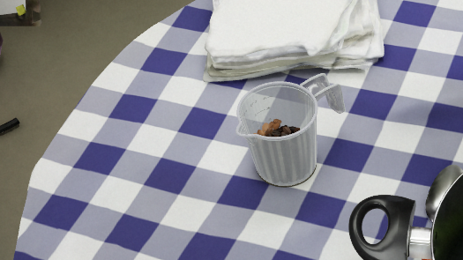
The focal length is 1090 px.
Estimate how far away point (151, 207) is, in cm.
115.4
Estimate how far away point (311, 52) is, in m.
1.227
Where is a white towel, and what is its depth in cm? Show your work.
Position in the image: (265, 31)
Endpoints: (213, 13), (349, 16)
Size in the image = √((349 − 213)² + (16 − 13)²) = 136 px
Physical size ≈ 16.8 cm
Depth = focal length × physical size ÷ size in the image = 1090 × 16.8 ÷ 136 = 134.6 cm
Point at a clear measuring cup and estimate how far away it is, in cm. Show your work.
Position in the image: (295, 159)
Endpoints: (283, 82), (301, 184)
Size in the image = √((301 − 283)² + (184 − 82)²) = 104 px
Physical size ≈ 10.9 cm
Depth = focal length × physical size ÷ size in the image = 1090 × 10.9 ÷ 104 = 114.2 cm
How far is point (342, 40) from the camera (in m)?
1.251
